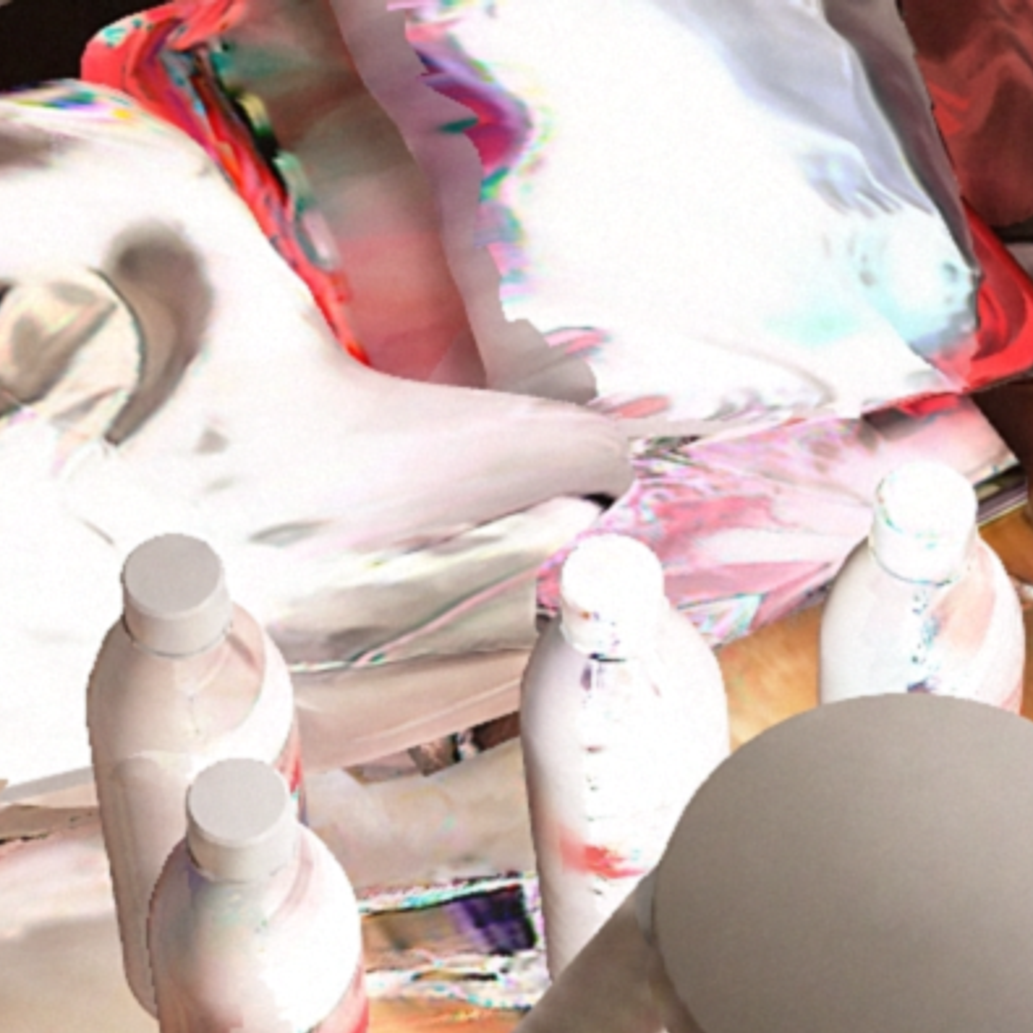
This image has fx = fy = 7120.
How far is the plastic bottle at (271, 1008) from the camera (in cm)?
211.6
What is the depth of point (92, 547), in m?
2.287
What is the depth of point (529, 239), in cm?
235.2
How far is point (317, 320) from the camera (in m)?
2.348
